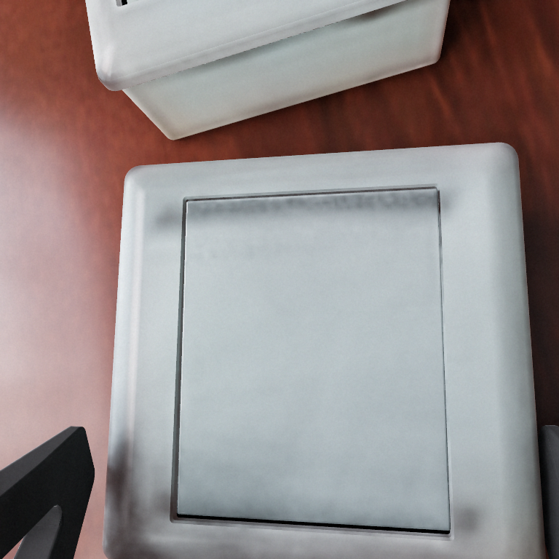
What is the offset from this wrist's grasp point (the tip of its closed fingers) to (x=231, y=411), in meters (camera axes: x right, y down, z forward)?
(-0.015, -0.007, 0.001)

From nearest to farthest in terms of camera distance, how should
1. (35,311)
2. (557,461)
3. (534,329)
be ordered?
1. (557,461)
2. (534,329)
3. (35,311)

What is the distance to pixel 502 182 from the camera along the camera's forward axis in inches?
4.24

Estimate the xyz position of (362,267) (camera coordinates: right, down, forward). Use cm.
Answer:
(1.7, -0.2, 10.9)

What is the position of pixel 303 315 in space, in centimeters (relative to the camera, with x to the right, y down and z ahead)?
(0.5, 0.7, 11.0)

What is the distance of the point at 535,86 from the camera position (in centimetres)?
15.2

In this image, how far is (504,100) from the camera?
15.3 cm

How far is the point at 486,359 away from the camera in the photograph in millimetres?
102

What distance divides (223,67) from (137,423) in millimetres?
89

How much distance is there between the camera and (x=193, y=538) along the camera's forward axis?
10.6 centimetres

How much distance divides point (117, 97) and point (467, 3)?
0.367 ft

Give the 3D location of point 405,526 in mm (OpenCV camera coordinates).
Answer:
(23, 46, 101)

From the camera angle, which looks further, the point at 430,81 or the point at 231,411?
the point at 430,81

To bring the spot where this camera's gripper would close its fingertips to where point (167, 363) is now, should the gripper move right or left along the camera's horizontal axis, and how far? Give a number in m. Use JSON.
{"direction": "left", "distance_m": 0.029}

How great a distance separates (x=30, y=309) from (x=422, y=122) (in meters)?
0.13

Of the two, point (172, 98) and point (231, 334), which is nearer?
point (231, 334)

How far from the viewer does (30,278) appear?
172 millimetres

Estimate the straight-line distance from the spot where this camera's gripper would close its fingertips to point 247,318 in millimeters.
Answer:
29

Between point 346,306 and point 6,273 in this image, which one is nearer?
point 346,306

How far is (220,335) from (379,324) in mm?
32

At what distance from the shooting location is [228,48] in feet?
0.43

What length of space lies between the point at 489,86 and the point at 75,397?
151 mm

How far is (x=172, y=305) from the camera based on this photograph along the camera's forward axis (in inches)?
4.54

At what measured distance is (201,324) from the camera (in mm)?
114

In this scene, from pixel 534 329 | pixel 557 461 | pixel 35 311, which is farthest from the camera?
pixel 35 311

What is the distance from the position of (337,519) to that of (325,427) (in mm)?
17
